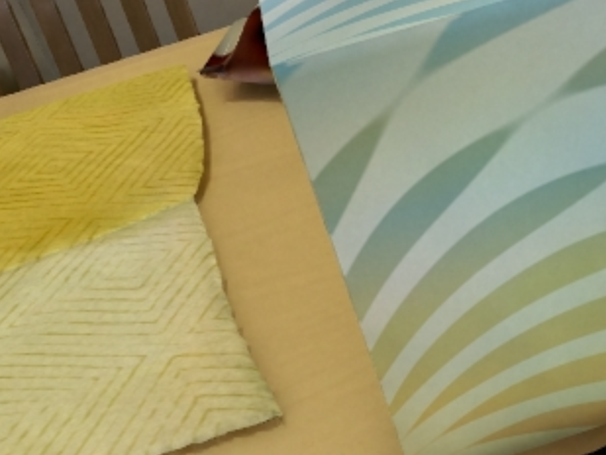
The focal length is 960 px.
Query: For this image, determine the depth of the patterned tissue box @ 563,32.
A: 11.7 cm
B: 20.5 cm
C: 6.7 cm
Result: B
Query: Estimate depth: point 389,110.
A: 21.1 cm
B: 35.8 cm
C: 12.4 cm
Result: A
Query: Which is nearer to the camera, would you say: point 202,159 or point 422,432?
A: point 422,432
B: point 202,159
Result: A
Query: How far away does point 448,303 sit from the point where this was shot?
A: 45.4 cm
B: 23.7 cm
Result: B
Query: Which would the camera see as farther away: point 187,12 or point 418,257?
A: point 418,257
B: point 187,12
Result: B
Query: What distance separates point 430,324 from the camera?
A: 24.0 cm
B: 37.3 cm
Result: A
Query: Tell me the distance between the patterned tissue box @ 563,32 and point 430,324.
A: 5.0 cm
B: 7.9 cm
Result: B
